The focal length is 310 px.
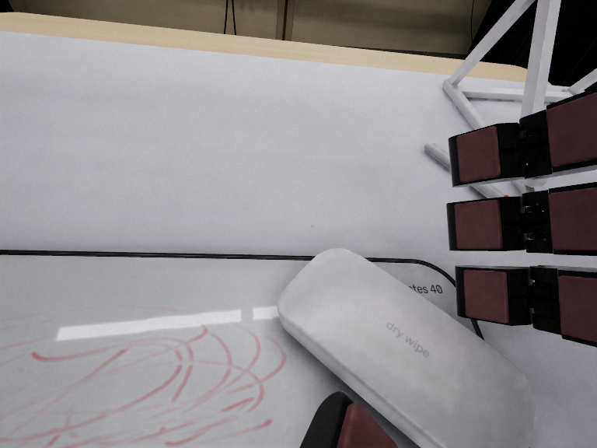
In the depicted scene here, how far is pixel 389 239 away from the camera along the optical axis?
229mm

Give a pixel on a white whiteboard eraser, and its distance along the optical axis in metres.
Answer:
[467, 404], 0.134 metres

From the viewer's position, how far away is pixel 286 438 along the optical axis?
14.2 cm

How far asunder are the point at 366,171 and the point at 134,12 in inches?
63.31

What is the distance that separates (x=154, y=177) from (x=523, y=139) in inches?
9.10

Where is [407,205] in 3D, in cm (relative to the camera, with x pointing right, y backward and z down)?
(8.8, -25.3, -1.5)

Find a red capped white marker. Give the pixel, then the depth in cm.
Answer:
(443, 159), 28.4 cm

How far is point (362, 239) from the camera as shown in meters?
0.226

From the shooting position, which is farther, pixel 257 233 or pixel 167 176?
pixel 167 176

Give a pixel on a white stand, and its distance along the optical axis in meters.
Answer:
[543,37], 0.254 meters

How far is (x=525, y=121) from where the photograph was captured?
14.3cm

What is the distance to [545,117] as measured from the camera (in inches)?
5.35

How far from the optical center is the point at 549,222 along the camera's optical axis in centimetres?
14.1

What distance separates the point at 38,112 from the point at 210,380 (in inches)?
10.61

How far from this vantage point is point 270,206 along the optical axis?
0.768 feet

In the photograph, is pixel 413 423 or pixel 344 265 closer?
pixel 413 423

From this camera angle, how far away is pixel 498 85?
1.342ft

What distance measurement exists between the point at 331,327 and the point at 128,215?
0.510 ft

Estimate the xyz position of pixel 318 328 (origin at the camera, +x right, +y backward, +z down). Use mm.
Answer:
(9, -148, 49)

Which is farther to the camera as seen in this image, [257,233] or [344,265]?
[257,233]
